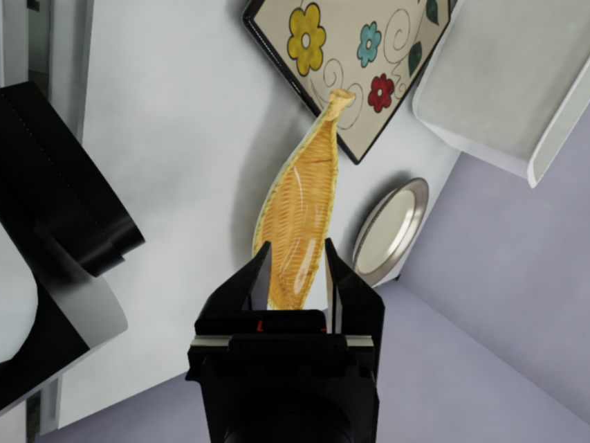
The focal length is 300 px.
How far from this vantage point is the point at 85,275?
7.0cm

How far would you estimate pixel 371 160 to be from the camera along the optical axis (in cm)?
41.1

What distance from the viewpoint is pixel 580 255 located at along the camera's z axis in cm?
53.2

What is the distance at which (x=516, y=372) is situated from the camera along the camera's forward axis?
0.605 metres

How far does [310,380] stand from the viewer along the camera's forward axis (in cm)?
12.5

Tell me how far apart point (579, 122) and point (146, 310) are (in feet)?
2.477

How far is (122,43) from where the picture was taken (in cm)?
17.1

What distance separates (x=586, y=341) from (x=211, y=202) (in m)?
0.719

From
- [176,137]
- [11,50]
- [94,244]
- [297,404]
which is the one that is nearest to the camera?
[94,244]

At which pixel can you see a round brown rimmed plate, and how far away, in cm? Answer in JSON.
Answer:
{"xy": [407, 210], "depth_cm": 56.8}

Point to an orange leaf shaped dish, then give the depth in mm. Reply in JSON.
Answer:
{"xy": [287, 212], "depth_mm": 329}

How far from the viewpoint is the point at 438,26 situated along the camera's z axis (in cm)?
34.3

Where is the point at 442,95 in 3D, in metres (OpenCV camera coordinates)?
(0.185, -0.158, 0.364)

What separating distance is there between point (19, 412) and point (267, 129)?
28.8 cm

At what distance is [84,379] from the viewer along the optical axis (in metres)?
0.262

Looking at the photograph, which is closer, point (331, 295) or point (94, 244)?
point (94, 244)

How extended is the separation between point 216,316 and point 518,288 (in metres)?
0.692

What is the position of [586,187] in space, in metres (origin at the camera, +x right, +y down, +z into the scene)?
(0.541, -0.064, 0.522)

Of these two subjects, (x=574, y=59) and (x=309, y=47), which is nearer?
(x=309, y=47)
